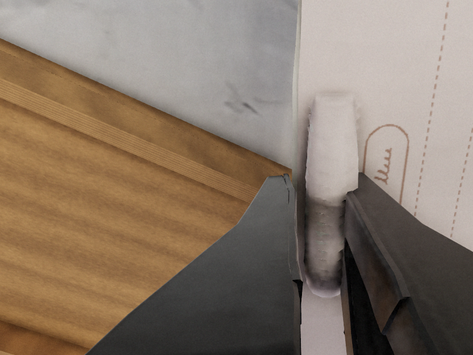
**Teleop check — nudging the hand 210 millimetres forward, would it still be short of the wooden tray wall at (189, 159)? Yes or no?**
no

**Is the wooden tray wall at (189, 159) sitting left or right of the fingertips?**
left

